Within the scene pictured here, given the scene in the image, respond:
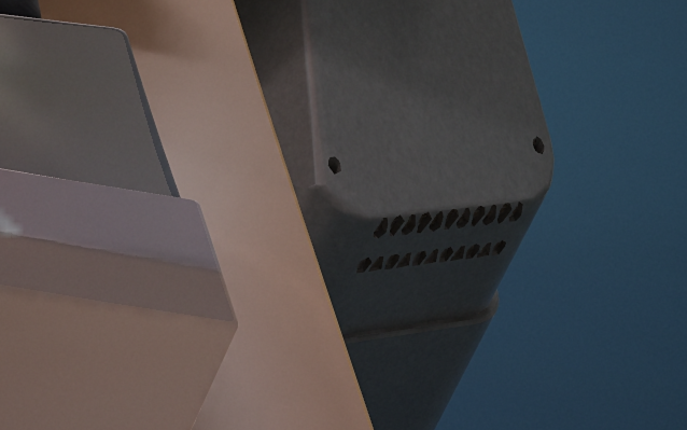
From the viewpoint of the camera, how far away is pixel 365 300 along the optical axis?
188.1 centimetres

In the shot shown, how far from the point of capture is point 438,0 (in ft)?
6.30

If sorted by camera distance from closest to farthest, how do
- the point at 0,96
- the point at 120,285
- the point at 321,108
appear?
the point at 120,285 → the point at 0,96 → the point at 321,108

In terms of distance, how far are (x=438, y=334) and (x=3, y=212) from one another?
4.079ft

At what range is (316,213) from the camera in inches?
71.65

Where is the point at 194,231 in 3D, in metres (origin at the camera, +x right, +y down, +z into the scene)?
(-0.039, 0.004, 0.743)

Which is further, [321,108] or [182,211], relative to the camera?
[321,108]

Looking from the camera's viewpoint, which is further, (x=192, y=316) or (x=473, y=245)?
(x=473, y=245)

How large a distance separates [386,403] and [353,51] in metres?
0.26

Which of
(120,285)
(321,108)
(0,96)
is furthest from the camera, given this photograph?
(321,108)

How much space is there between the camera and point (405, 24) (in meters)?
1.89

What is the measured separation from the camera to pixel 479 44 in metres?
1.93

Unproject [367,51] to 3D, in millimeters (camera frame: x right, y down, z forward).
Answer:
(16, -106, 1866)

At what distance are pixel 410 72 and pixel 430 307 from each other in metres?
0.16

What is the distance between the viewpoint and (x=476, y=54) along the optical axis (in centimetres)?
192.6

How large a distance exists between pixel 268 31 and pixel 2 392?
3.804ft

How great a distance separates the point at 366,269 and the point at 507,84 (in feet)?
0.57

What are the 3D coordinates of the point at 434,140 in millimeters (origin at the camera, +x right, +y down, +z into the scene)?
(60, -49, 1879)

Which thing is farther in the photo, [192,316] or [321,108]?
[321,108]

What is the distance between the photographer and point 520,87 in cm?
194.2

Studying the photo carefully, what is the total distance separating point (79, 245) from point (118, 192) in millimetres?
30

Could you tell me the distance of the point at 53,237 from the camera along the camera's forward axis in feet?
2.35

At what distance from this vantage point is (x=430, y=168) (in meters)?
1.87
